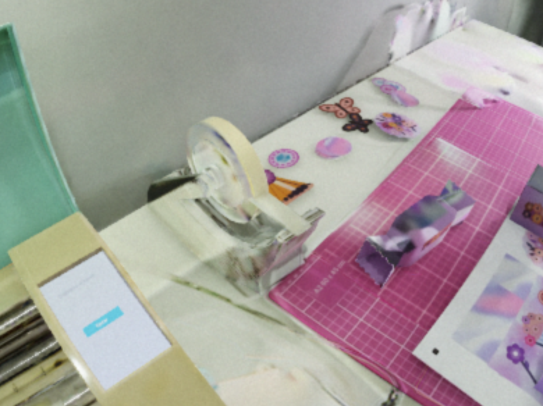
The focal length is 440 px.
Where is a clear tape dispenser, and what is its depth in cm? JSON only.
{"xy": [184, 209], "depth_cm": 46.6}
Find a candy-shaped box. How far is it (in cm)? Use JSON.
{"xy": [397, 252], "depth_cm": 41.5}
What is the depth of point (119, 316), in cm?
29.8
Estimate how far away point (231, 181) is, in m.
0.415
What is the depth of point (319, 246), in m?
0.477
